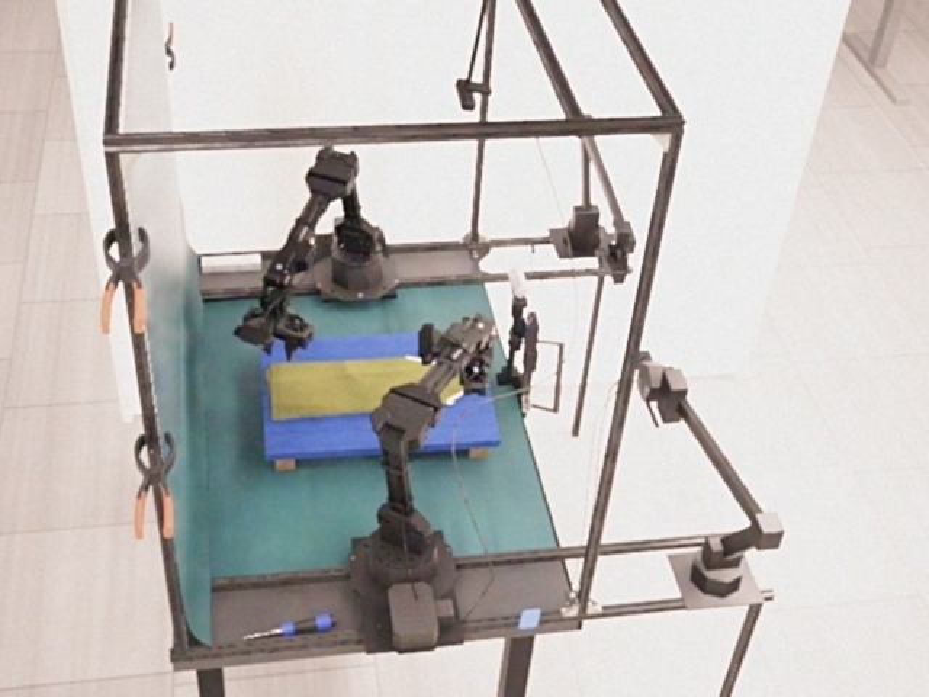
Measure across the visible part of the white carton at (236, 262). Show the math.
True size ≈ 14.2 cm
Edges: (202, 265), (259, 261)
Size in the image = √((259 - 202)² + (265 - 261)²) = 57 px
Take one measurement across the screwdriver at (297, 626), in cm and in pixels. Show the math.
True size ≈ 17.3 cm
Edges: (243, 638), (336, 619)
Size in the image = √((336 - 243)² + (638 - 619)²) = 95 px
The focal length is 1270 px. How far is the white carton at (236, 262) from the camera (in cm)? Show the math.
Depth = focal length · true size / size in the image = 1270 · 14.2 / 57 = 316.4 cm
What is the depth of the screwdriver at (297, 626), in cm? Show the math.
Depth = focal length · true size / size in the image = 1270 · 17.3 / 95 = 231.3 cm
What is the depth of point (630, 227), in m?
2.957
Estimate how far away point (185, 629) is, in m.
2.272
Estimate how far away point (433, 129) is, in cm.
165.7
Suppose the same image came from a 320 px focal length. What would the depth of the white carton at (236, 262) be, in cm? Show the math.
Depth = focal length · true size / size in the image = 320 · 14.2 / 57 = 79.7 cm
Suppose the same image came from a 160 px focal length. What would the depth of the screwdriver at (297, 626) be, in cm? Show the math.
Depth = focal length · true size / size in the image = 160 · 17.3 / 95 = 29.1 cm
